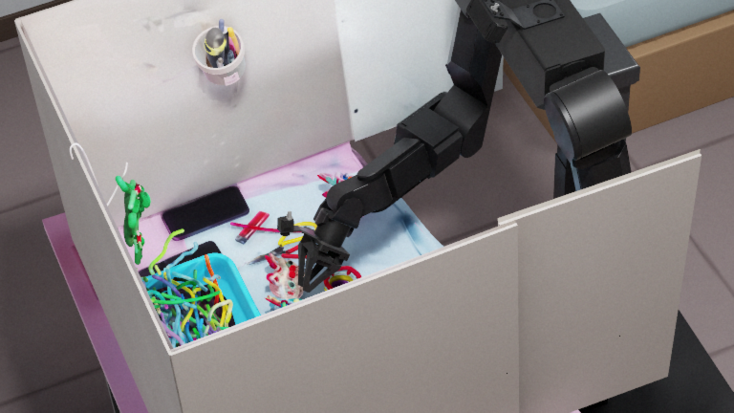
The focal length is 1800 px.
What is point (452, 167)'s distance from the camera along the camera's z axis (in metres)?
4.698

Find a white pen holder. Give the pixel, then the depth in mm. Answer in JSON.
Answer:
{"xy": [238, 68], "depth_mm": 3312}

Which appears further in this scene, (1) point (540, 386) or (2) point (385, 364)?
(1) point (540, 386)

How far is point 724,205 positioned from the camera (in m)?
4.564

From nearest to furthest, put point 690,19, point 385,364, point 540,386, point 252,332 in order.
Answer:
1. point 252,332
2. point 385,364
3. point 540,386
4. point 690,19

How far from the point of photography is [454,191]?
15.225 ft

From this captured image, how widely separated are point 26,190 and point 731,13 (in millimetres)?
1893

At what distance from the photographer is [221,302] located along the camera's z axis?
3.320 meters

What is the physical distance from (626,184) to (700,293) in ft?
5.335

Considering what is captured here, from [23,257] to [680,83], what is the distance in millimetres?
1752

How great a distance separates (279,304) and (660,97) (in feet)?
5.487

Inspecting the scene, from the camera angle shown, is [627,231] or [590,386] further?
[590,386]

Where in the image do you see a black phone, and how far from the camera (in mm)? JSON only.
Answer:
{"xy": [205, 214], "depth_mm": 3611}

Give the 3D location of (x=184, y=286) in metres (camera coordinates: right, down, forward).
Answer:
(-0.342, 0.150, 3.374)

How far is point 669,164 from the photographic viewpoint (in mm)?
2831

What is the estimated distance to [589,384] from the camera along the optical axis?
10.530 ft

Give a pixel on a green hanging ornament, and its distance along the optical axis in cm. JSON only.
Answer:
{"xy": [133, 210], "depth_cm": 303.4}

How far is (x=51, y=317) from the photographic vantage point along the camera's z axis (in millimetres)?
4423

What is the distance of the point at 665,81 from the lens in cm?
465.2

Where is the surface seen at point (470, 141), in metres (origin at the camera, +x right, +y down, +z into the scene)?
(0.199, -0.126, 3.447)
